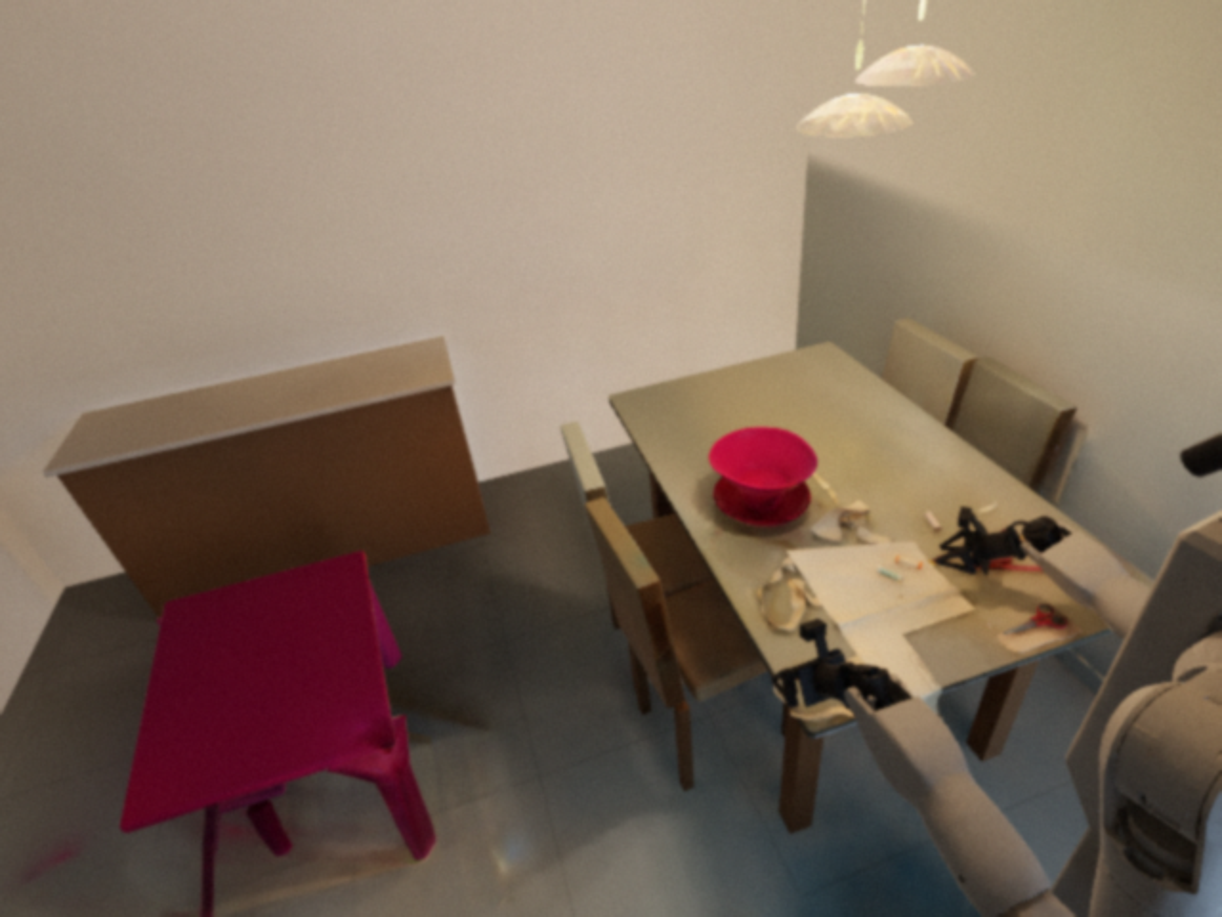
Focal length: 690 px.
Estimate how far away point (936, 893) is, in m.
1.785
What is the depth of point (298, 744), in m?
1.753
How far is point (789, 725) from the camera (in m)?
1.710
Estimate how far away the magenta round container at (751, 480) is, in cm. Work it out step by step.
Physical size ≈ 22.7 cm
Edges: (721, 476), (809, 476)
Size in the image = 809 - 721 = 88 px
Distance from the camera = focal length * physical size / size in the image = 690 * 22.7 / 88 = 178.0 cm
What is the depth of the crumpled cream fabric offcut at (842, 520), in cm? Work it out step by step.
Physical size ≈ 15.4 cm
Edges: (817, 535), (867, 506)
Size in the image = sqrt((867 - 817)^2 + (535 - 506)^2) = 58 px
Distance from the camera = focal length * physical size / size in the image = 690 * 15.4 / 58 = 183.2 cm
